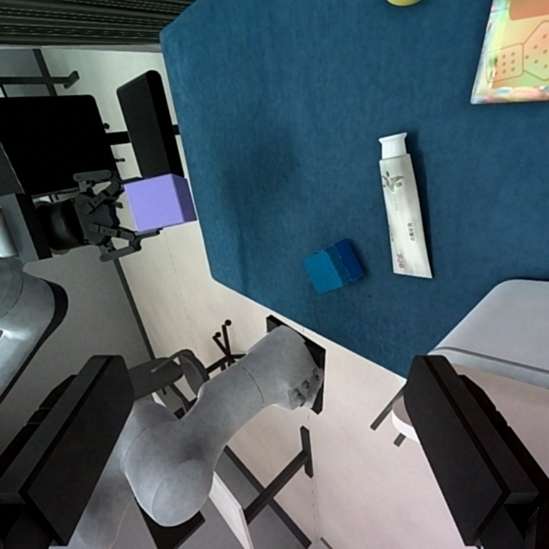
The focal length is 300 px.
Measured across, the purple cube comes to 4 in.
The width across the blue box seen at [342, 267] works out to 3 in.
